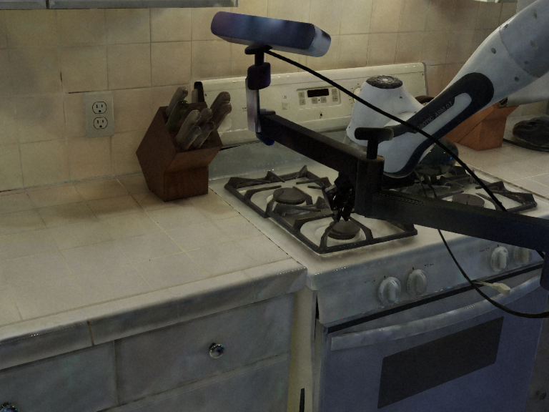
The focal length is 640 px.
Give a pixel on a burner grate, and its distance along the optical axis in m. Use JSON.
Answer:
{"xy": [282, 212], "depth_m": 1.460}

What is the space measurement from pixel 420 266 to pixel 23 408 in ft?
2.707

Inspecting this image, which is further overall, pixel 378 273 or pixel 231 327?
pixel 378 273

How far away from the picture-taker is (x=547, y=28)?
38.53 inches

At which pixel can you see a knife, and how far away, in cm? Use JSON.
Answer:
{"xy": [187, 122], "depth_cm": 134.9}

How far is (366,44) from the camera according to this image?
1.912 metres

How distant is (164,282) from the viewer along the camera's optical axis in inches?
46.25

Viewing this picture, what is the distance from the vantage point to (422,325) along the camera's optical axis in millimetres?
1366

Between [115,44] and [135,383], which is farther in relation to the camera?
[115,44]

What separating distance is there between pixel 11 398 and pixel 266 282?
47.7 centimetres

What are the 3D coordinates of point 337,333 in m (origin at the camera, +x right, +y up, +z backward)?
(0.129, -0.261, -1.300)

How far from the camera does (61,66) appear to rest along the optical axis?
1485mm

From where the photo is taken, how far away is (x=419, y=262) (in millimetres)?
1372

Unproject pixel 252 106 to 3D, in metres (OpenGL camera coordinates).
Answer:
(-0.026, 0.118, -0.757)

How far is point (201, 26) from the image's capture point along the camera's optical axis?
162.5 cm

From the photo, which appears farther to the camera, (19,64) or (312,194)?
(312,194)

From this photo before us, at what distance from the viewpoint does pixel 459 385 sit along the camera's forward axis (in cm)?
158.6

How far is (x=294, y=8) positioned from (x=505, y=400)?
120.8cm

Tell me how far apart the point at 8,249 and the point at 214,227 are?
419mm
